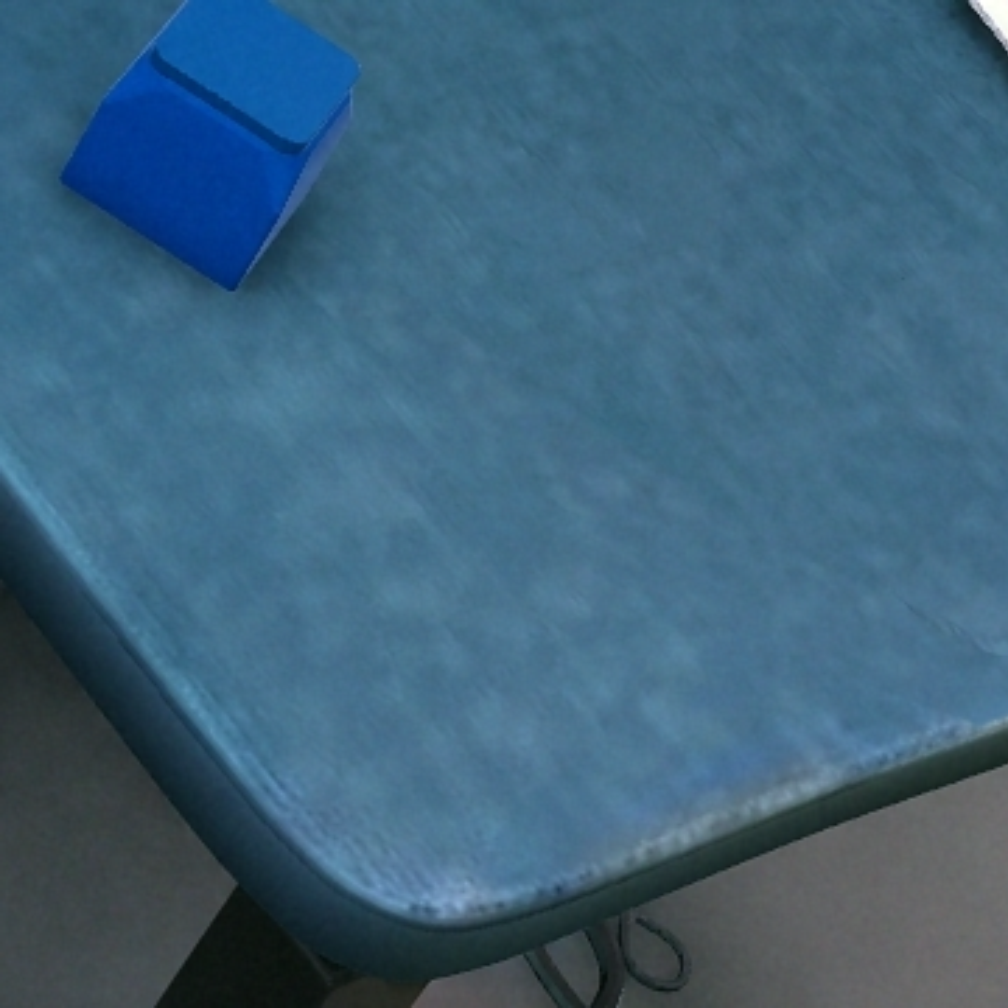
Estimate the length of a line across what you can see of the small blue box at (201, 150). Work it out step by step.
True size ≈ 8.3 cm
Edges: (145, 237), (290, 14)
Size in pixels = √((290 - 145)² + (237 - 14)²) = 266 px
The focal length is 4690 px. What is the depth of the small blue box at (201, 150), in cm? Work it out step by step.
Depth = focal length × true size / size in pixels = 4690 × 8.3 / 266 = 146.3 cm
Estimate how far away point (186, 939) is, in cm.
233.9
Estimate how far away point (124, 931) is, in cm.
232.2
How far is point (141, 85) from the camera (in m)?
1.41
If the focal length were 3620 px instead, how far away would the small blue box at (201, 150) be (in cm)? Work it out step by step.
Depth = focal length × true size / size in pixels = 3620 × 8.3 / 266 = 113.0 cm
